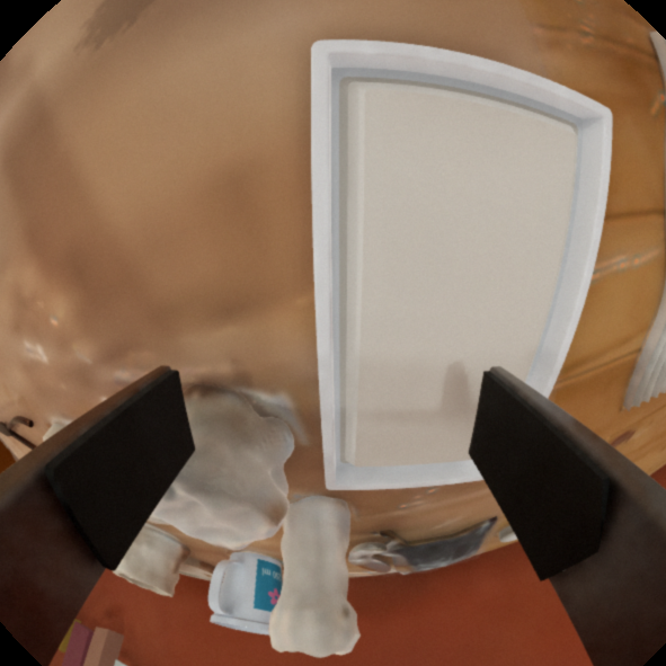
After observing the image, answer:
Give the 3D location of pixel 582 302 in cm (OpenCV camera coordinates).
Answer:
(10.3, -1.4, 9.7)

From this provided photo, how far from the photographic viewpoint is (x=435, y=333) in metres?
0.113

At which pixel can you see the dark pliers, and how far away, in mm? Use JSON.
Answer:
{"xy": [26, 423], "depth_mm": 176}

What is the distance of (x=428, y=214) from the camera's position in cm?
9.1

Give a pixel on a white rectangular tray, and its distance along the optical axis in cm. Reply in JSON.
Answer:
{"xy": [406, 317], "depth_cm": 11.0}

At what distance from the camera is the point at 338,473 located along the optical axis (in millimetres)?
161

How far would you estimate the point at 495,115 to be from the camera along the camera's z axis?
0.072 m

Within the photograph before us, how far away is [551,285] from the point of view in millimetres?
100

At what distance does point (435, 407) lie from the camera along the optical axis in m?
0.131

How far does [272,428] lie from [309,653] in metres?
0.135

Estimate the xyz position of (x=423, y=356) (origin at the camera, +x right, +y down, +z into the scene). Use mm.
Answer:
(36, 9, 118)

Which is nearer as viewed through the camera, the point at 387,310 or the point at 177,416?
the point at 177,416

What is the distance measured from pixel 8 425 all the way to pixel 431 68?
44.3 cm

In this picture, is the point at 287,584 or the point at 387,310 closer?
the point at 387,310

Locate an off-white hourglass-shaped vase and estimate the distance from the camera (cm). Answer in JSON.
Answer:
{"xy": [318, 566], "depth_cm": 15.0}

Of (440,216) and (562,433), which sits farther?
(440,216)

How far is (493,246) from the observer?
3.74 inches

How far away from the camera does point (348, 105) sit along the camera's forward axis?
0.081 metres

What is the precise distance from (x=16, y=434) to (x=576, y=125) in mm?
512

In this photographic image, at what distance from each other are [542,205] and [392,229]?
0.058 m
